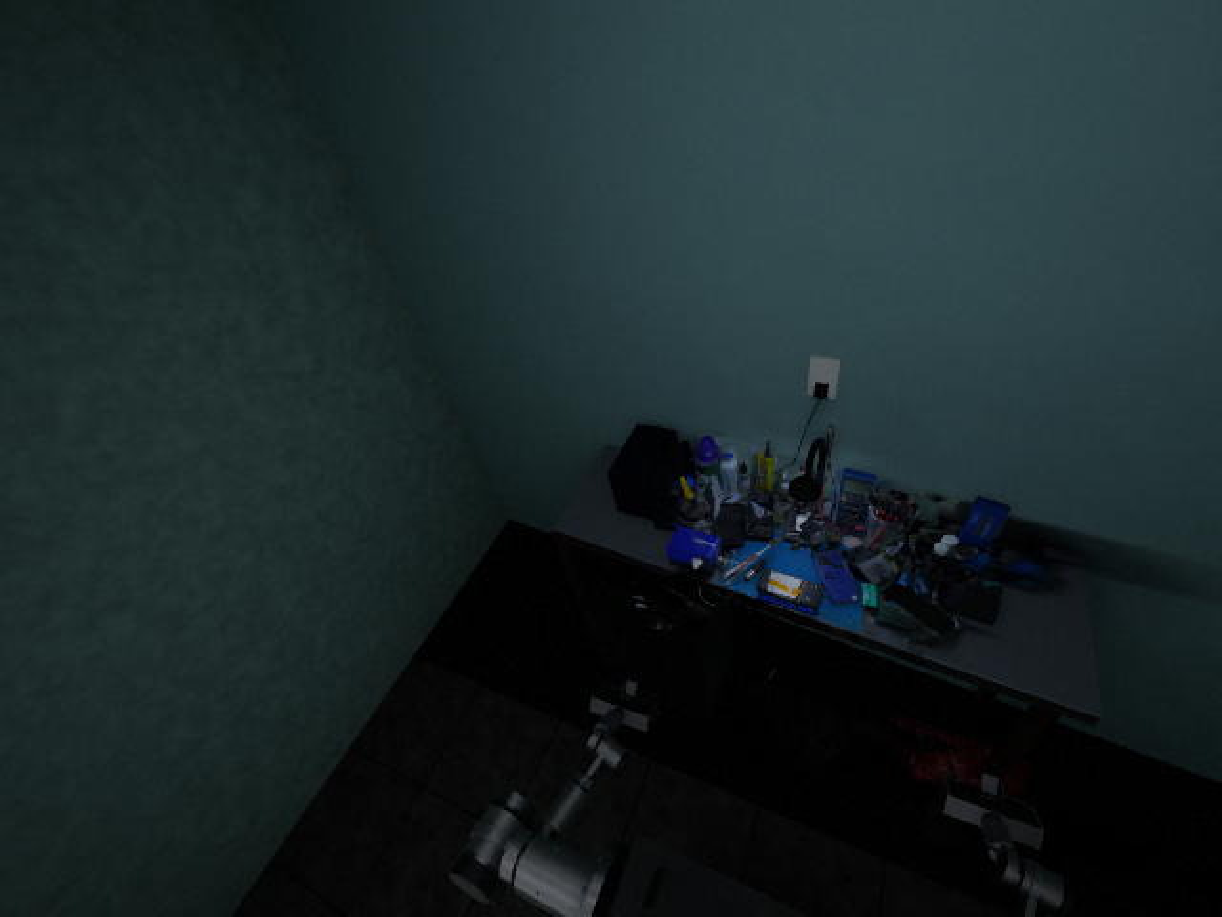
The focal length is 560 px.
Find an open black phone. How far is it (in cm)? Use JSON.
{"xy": [770, 587], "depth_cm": 150.7}
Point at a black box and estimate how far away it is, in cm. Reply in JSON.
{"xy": [642, 490], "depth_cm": 167.1}
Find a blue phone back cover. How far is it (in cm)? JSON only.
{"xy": [825, 558], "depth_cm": 154.7}
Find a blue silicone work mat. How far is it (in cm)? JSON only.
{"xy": [781, 564], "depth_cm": 156.2}
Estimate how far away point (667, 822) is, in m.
1.834
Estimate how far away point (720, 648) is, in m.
1.953
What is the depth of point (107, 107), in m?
1.222
